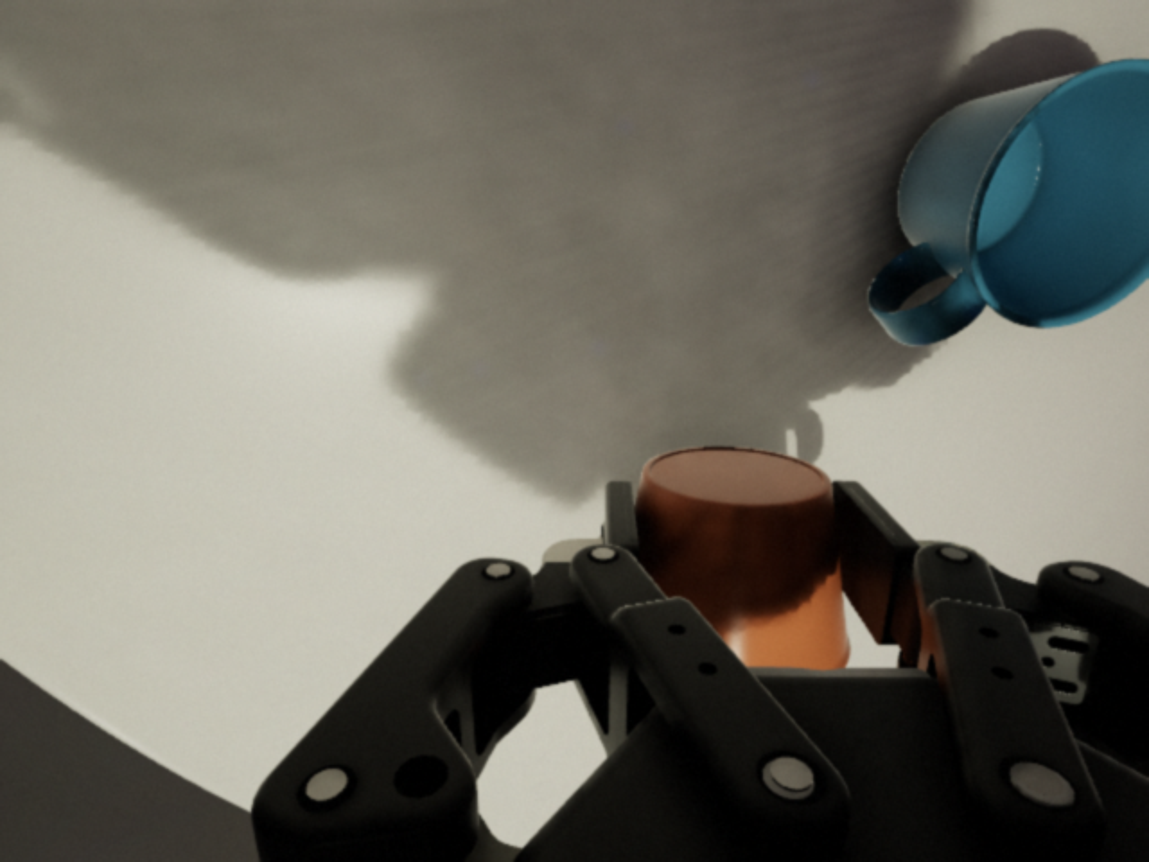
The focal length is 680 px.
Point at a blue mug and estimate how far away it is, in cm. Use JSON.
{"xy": [1026, 205], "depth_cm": 19.6}
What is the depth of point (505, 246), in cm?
17.8
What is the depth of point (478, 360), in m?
0.19
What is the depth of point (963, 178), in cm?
15.7
